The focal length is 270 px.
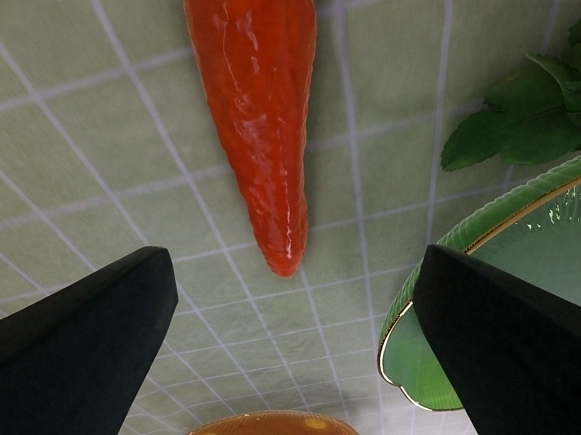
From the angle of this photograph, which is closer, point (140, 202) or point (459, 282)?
point (459, 282)

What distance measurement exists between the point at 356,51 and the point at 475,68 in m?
0.051

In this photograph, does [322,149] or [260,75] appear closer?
[260,75]

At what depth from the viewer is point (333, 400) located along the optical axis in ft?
0.940

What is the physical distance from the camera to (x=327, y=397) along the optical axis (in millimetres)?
284

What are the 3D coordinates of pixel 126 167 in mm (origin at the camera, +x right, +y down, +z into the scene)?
(-75, -23, 122)

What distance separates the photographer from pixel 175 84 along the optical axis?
0.103m

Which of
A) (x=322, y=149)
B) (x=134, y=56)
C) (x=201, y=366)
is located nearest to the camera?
(x=134, y=56)

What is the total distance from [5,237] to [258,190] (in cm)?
14.3

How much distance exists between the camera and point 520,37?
0.103 meters

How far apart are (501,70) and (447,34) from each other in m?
0.030

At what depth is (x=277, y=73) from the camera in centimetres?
7.4

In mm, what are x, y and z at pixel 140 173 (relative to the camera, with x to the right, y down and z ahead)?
(-70, -21, 124)

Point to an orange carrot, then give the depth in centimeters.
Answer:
(277, 66), 7.2 centimeters

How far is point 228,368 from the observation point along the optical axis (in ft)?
0.768

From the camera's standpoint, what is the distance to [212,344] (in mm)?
210

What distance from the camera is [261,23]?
0.217 ft

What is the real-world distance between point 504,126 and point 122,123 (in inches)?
6.19
